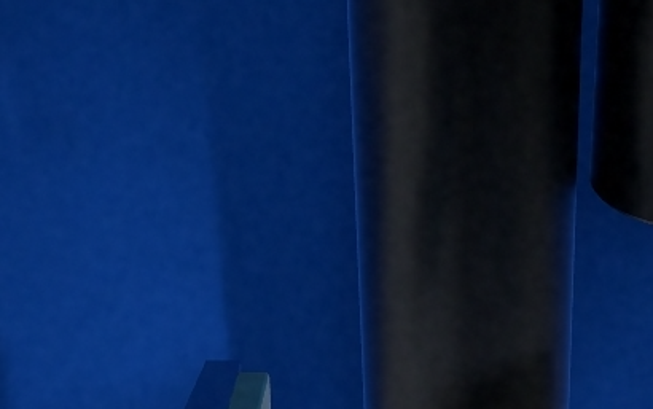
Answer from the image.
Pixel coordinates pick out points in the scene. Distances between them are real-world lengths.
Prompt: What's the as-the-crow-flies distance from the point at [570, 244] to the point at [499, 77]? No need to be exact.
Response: 1 inch

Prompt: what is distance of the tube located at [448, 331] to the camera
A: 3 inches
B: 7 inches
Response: B

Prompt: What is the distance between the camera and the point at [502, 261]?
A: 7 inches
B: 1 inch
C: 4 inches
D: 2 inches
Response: A

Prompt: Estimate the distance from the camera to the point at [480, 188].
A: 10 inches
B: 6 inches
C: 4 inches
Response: B

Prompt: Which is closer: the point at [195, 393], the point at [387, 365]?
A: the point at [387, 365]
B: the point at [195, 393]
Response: B

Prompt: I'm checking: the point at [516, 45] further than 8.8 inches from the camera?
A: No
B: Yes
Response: A

